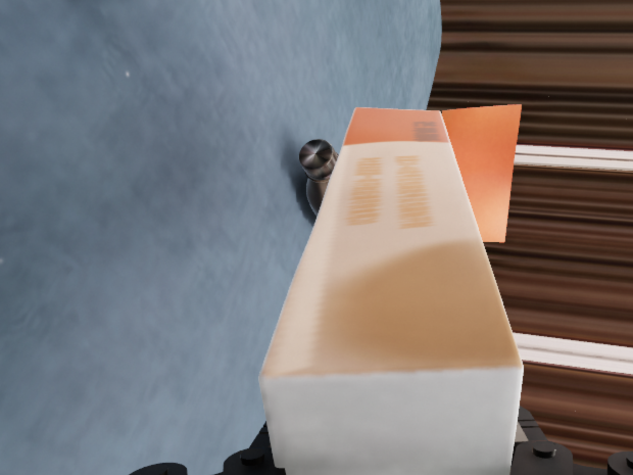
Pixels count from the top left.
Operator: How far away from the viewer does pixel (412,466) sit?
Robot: approximately 9.9 cm
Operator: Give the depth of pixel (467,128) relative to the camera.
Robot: approximately 29.0 cm
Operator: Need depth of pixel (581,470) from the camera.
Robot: approximately 9.9 cm
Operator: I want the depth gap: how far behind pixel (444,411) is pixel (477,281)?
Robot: approximately 2.2 cm
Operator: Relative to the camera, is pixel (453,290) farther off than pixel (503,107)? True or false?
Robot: false
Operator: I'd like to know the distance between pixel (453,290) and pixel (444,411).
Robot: approximately 3.0 cm
